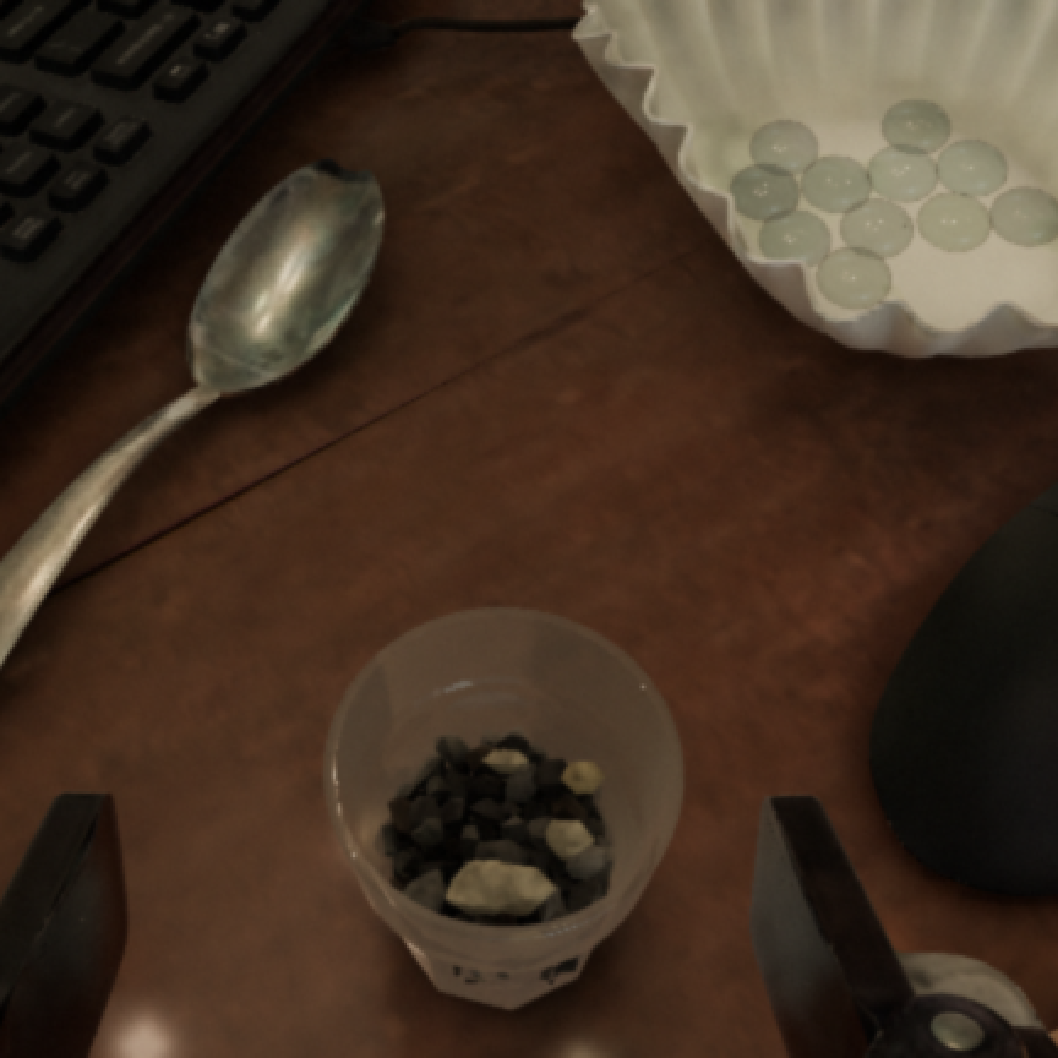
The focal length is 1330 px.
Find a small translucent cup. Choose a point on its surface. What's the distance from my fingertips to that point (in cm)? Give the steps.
Where the fingertips would meet: at (439, 812), depth ≈ 17.3 cm
Small translucent cup: at (562, 664), depth ≈ 21.5 cm
Ahead = object depth - fingertip depth = 21.5 - 17.3 = 4.2 cm
Right of the fingertips ≈ 2.0 cm
Down from the fingertips ≈ -1.5 cm
Straight-line distance = sqrt(ahead^2 + right^2 + down^2) = sqrt(4.2^2 + 2.0^2 + (-1.5)^2) = 4.9 cm
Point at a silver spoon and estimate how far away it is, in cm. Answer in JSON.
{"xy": [295, 265], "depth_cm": 33.1}
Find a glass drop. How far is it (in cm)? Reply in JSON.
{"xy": [907, 184], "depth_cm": 33.7}
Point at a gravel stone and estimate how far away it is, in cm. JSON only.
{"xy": [395, 846], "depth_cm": 22.2}
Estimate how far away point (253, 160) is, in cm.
36.5
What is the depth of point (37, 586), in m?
0.27
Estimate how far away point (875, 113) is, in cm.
36.6
